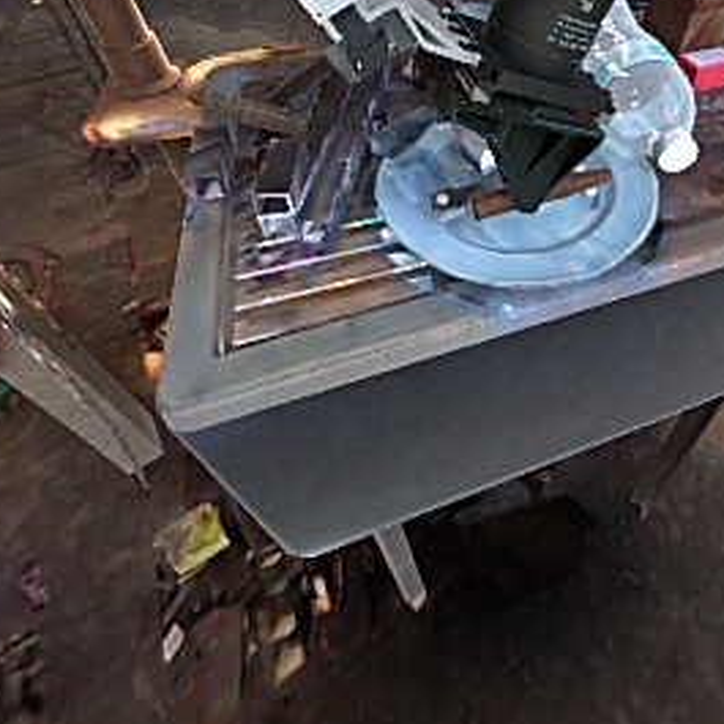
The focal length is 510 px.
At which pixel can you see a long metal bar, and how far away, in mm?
(331,187), 370 mm

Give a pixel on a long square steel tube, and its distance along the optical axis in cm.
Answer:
(326, 118), 41.2 cm

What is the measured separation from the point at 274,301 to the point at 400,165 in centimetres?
13.9

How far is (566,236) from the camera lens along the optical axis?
335 millimetres

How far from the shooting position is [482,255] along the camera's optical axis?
12.95 inches

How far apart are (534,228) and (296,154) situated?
0.18 metres

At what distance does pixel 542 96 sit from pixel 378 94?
0.883 ft

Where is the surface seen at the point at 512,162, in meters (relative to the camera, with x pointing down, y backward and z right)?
(-0.119, -0.272, 0.085)

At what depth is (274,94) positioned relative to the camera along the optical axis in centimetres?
41.1

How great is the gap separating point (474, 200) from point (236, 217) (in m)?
0.19

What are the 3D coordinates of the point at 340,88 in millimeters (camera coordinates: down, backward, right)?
(-255, -433, -28)

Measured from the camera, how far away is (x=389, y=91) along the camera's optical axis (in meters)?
0.46

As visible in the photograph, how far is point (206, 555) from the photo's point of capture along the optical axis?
4.463ft

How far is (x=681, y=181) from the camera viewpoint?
350mm

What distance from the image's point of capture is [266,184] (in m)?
0.35

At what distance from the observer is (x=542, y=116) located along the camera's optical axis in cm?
23.3
